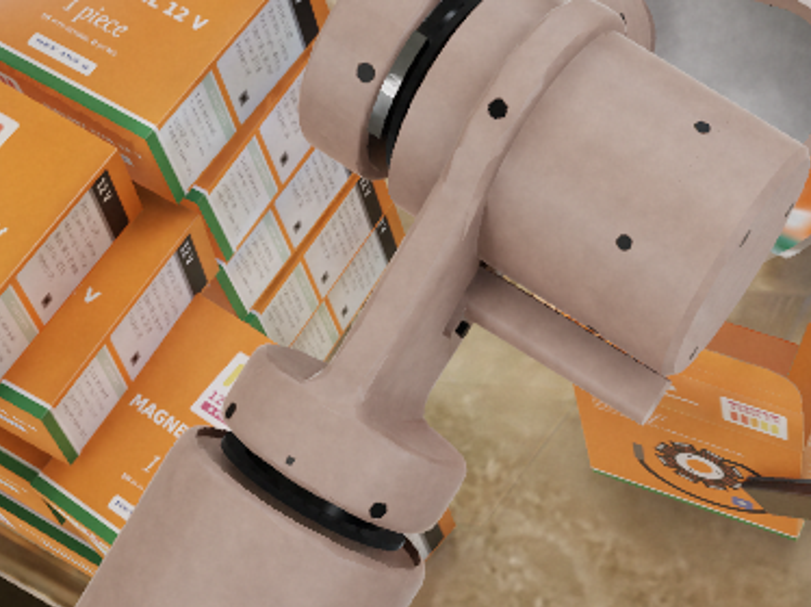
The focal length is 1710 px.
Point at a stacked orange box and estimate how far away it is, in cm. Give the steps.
Location: (70, 393)
Edge pixels: (28, 442), (187, 208)
Size in the image = √((187 - 28)² + (442 - 208)²) = 283 px
Real size ≈ 11.3 cm
Distance from the camera = focal length · real size / size in the image = 1710 · 11.3 / 283 = 68.3 cm
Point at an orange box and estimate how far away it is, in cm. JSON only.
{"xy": [230, 181], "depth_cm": 70.1}
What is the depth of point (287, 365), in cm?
37.9
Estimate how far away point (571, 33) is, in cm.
36.2
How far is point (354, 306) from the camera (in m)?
0.880
